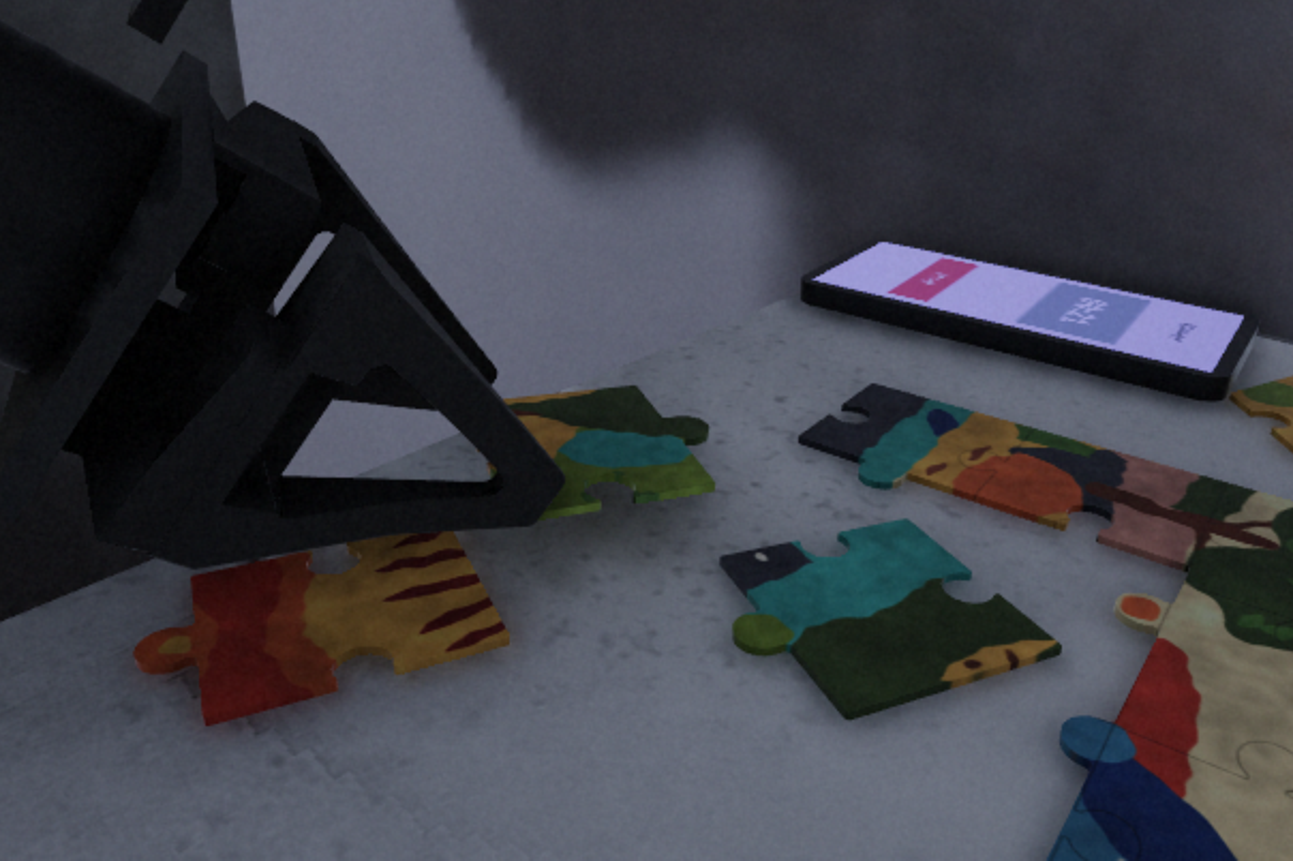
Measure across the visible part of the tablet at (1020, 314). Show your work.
Physical size: about 16.4 cm
Edge pixels: (810, 272), (1245, 361)
Apparent size = sqrt((1245 - 810)^2 + (361 - 272)^2) = 444 px
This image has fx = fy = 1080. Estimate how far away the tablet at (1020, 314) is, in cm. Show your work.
Depth = focal length * physical size / apparent size = 1080 * 16.4 / 444 = 39.9 cm
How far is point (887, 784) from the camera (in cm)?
20.2
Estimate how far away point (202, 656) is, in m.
0.225
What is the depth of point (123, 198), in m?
0.188
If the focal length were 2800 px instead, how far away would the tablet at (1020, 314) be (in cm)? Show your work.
Depth = focal length * physical size / apparent size = 2800 * 16.4 / 444 = 103.4 cm
